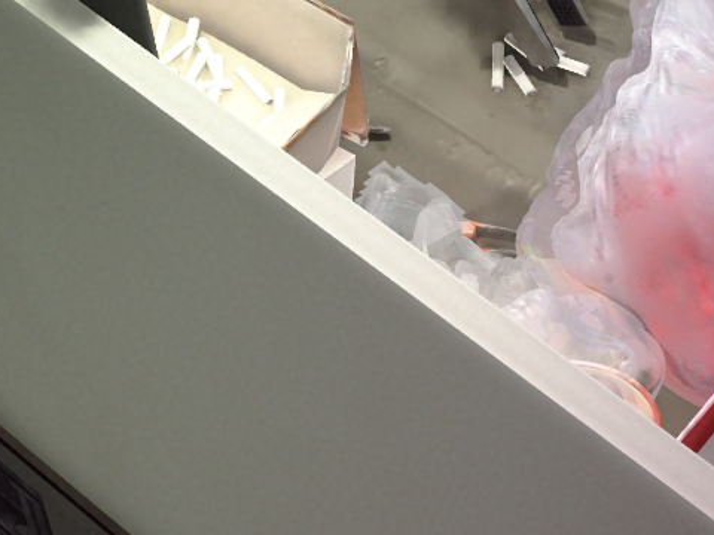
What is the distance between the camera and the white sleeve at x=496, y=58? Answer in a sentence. The camera sees the white sleeve at x=496, y=58 at a depth of 7.1 feet.
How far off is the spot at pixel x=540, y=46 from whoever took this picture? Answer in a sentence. The scene depth at the spot at pixel x=540, y=46 is 6.9 feet.
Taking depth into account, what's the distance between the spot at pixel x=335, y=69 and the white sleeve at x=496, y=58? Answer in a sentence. The real-world distance between the spot at pixel x=335, y=69 and the white sleeve at x=496, y=58 is approximately 0.8 feet.
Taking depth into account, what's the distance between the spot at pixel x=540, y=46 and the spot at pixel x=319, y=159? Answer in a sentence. As the crow flies, the spot at pixel x=540, y=46 to the spot at pixel x=319, y=159 is 0.7 feet.
